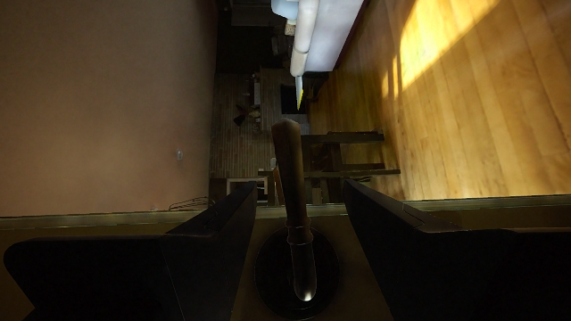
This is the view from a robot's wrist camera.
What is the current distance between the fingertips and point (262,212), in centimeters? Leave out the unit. 7.3
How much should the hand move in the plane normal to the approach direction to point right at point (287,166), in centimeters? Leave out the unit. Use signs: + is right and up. -0.7, 1.0
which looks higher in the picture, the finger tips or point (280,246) the finger tips
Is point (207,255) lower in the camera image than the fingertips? yes
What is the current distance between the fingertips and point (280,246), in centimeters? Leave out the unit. 6.8
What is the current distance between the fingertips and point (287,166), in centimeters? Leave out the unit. 1.5
